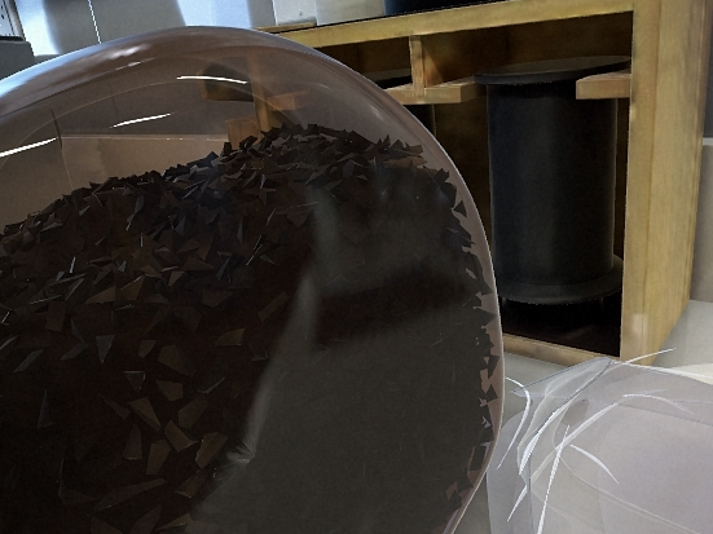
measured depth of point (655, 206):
293 mm.
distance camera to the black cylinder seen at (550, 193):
330 mm.
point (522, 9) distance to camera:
291 mm.
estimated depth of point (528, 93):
316 mm.
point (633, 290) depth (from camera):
304 mm.
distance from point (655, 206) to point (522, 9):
115 mm.
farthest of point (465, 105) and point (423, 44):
Point (465, 105).
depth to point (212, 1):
620 mm.
